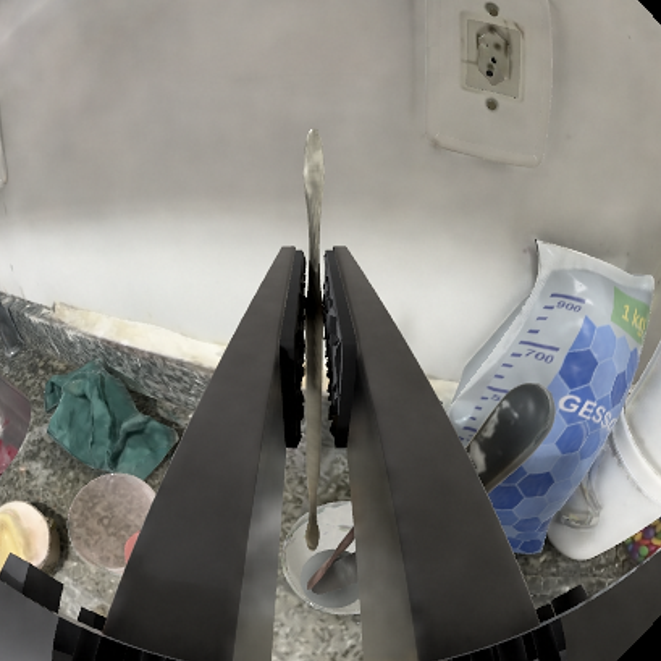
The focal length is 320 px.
Query: Camera distance of the grey metal tap at (8, 338)? Reply in plain English.
Result: Approximately 34.8 centimetres.
Query: For the green cloth at (118, 440) and the surface at (419, 538), how much farther from the camera is the first? Reply in plain English.
Result: The green cloth at (118, 440) sits 23.9 centimetres further back.
Query: Length of the straight line joining the green cloth at (118, 440) and the surface at (283, 364)? Reply in plain English.
Result: About 31.4 centimetres, straight-line.
Query: Tell me how far it is between the surface at (33, 535) and the grey metal tap at (8, 338). Reply in plain English.
Result: It comes to 39.5 centimetres.
